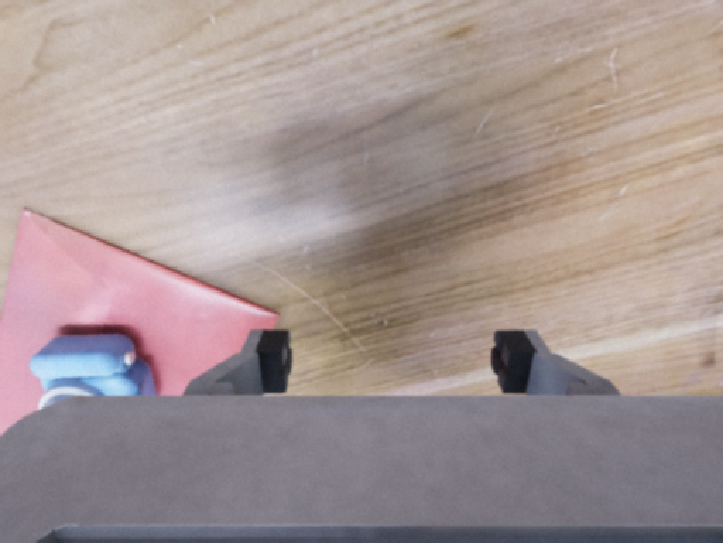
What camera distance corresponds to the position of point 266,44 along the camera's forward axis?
221 mm

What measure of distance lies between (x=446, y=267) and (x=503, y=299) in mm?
46

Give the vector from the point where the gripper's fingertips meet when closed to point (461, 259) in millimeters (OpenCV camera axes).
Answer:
(52, -36, 105)

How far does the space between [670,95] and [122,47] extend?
295 mm

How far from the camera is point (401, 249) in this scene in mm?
269

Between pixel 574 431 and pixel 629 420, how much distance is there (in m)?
0.01

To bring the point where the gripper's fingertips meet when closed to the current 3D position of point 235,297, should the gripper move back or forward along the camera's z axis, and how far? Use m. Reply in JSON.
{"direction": "forward", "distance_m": 0.107}

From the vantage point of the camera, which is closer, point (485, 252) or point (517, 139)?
point (517, 139)

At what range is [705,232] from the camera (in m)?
0.27

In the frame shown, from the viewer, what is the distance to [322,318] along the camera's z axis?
0.29 m

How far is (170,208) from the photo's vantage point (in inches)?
9.99

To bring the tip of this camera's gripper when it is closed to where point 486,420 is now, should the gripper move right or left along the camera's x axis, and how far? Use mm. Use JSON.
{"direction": "right", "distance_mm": 19}

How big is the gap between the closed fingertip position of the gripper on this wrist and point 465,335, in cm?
14.3

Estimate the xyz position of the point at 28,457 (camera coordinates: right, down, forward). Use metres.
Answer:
(-0.075, 0.042, 0.096)

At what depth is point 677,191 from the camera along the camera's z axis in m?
0.26

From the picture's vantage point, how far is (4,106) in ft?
0.75

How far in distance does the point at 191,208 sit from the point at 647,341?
319 mm

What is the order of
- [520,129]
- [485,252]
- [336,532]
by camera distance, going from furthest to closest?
[485,252] → [520,129] → [336,532]

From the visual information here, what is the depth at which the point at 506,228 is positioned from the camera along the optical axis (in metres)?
0.27

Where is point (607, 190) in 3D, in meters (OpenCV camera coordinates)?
(0.149, -0.049, 0.258)

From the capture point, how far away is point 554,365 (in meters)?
0.14

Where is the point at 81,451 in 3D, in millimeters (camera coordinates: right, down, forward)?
(-64, 41, 97)

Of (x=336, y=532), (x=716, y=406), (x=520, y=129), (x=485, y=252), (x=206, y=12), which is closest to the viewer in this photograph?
(x=336, y=532)

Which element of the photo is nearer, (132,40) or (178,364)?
(132,40)

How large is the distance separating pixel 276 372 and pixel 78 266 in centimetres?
18.5

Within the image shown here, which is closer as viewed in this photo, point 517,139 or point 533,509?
point 533,509

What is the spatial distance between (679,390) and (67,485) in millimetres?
383
